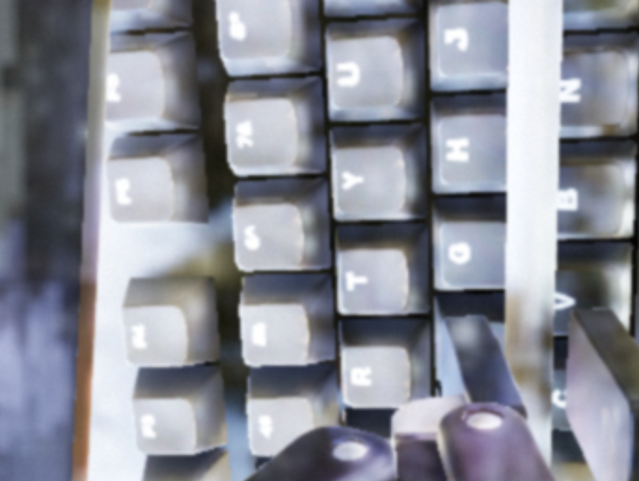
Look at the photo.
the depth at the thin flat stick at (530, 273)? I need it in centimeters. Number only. 16.1
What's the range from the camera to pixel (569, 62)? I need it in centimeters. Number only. 16.2
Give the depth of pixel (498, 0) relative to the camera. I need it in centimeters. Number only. 16.1
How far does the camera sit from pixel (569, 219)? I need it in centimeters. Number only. 16.8
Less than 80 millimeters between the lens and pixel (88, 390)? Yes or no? No
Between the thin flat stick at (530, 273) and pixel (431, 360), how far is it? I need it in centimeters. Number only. 3.5
